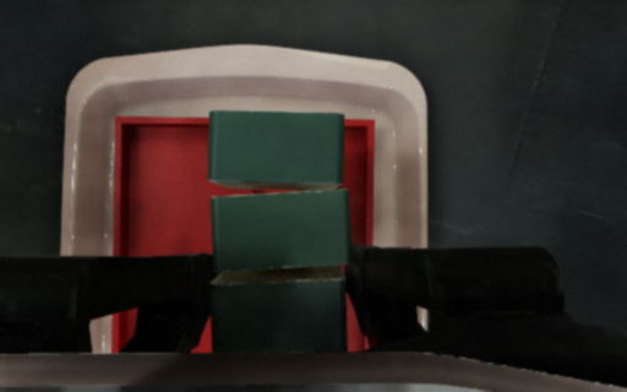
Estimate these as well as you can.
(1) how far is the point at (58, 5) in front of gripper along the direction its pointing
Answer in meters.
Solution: That'd be 0.078 m.
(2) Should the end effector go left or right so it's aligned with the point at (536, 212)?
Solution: For the point at (536, 212), it's right.
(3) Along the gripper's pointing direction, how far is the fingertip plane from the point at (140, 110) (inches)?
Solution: Something like 2.5 in.
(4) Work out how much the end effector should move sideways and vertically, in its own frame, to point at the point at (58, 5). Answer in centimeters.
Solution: Go 10.3 cm to the left and 8.7 cm up.
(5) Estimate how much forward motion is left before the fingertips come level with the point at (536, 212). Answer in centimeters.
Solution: 5.1 cm forward.
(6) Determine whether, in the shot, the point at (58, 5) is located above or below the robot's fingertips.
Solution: The point at (58, 5) appears above the robot's fingertips in the shot.
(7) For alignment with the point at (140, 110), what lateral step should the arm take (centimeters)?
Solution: Something like 6.6 cm to the left.
